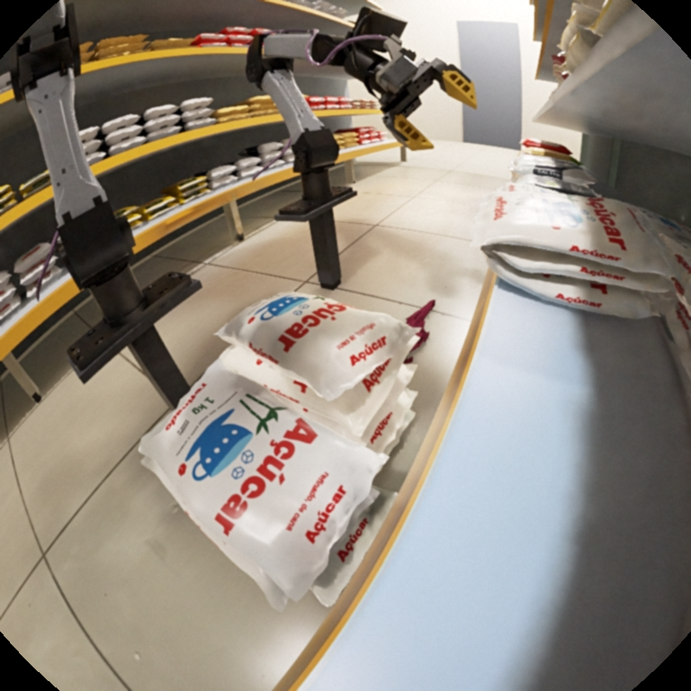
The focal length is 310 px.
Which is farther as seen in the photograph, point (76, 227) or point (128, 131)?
point (128, 131)

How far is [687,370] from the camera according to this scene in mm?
167

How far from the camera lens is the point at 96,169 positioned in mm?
589

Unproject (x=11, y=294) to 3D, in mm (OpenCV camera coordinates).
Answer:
(-936, -142, 489)

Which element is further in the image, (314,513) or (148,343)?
(148,343)

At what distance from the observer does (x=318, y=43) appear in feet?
1.063

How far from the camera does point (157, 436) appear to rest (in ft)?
0.902

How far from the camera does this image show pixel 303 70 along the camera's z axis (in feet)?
4.478

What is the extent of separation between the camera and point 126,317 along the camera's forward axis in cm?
31.0

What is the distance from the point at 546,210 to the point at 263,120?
127.2cm

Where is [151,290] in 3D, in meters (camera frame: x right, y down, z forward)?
(-0.273, -0.078, 0.371)

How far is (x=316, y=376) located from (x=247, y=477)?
10.8cm

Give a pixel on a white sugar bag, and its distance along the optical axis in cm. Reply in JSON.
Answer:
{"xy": [550, 223], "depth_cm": 24.5}

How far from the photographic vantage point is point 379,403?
30.5cm

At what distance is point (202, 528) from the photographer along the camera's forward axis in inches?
9.40

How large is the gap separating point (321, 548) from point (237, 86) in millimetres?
1955

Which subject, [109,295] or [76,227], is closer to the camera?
[76,227]

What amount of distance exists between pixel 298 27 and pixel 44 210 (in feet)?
5.558
